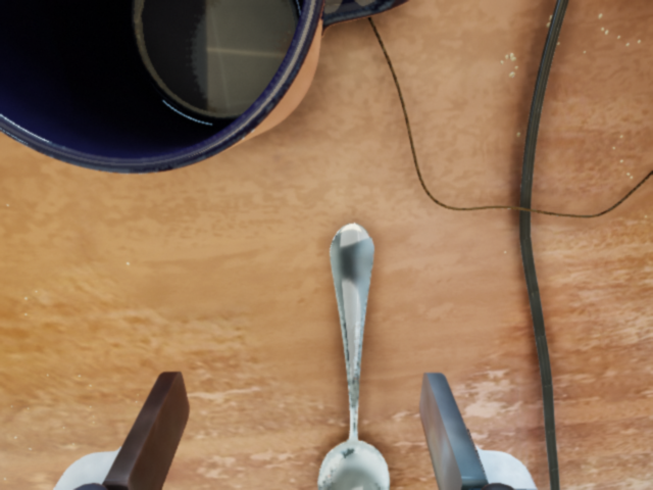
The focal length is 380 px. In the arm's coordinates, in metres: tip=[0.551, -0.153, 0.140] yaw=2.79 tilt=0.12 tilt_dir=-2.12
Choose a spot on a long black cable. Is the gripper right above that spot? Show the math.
Long black cable: at (545, 384)
Where the gripper would land: (309, 293)
Gap right in the picture ≈ 0.130 m
Gap up in the picture ≈ -0.053 m
Picture right, in the arm's axes = (cos(yaw), sin(yaw)) = (cos(2.79), sin(2.79)) = (-0.939, 0.344)
Picture up, in the arm's axes = (-sin(yaw), cos(yaw)) = (-0.344, -0.939)
Move = gap right × picture right + gap up × picture up = 0.130 × (-0.939, 0.344) + (-0.053) × (-0.344, -0.939) = (-0.104, 0.094) m
Target = tip + move = (0.551, -0.153) + (-0.104, 0.094) = (0.447, -0.059) m
Distance to move = √((-0.104)² + 0.094²) = 0.140 m
Lined up (within 0.02 m)? 0.140 ≥ 0.02, so no
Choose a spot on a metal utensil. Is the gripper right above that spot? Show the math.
Metal utensil: at (350, 257)
Where the gripper would land: (309, 293)
Gap right in the picture ≈ 0.020 m
Gap up in the picture ≈ 0.021 m
Picture right, in the arm's axes = (cos(yaw), sin(yaw)) = (cos(2.79), sin(2.79)) = (-0.939, 0.344)
Picture up, in the arm's axes = (-sin(yaw), cos(yaw)) = (-0.344, -0.939)
Move = gap right × picture right + gap up × picture up = 0.020 × (-0.939, 0.344) + 0.021 × (-0.344, -0.939) = (-0.026, -0.013) m
Target = tip + move = (0.551, -0.153) + (-0.026, -0.013) = (0.525, -0.166) m
Distance to move = √((-0.026)² + (-0.013)²) = 0.029 m
Lined up (within 0.02 m)? 0.029 ≥ 0.02, so no
